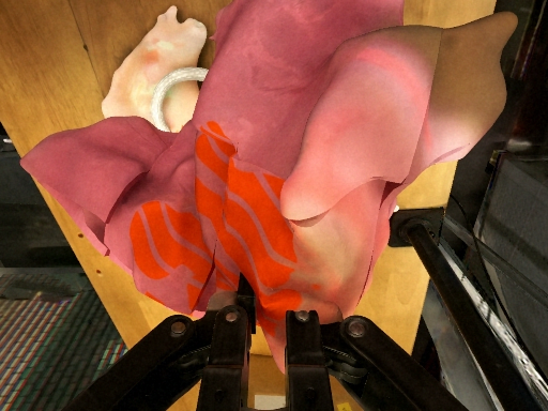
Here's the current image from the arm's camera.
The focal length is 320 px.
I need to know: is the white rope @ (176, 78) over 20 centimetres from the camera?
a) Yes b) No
a

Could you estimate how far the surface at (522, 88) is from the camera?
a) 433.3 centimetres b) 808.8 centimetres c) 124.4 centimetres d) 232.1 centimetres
c

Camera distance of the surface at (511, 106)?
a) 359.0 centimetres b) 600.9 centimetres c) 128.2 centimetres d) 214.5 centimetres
c

